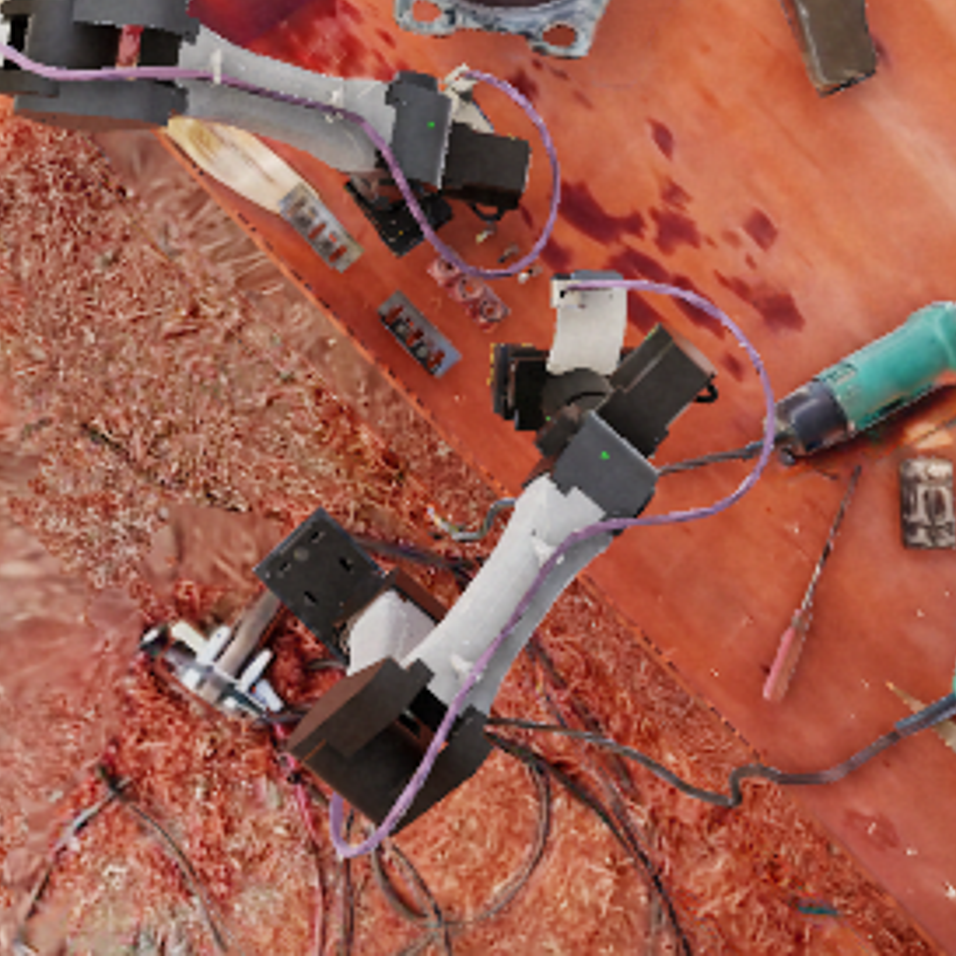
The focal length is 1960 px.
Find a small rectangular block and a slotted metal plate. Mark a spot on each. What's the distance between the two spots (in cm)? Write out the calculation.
Small rectangular block: at (919, 530), depth ≈ 176.6 cm
Slotted metal plate: at (400, 302), depth ≈ 169.1 cm
Difference across the image ≈ 50.4 cm
Depth difference = 176.6 - 169.1 = 7.5 cm
Distance = √(difference across the image² + depth difference²) = √(50.4² + 7.5²) = 51.0 cm
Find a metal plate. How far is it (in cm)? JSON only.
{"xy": [478, 295], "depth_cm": 170.2}
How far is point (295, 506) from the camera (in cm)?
244.0
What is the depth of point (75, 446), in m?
2.391
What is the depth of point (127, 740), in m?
2.384
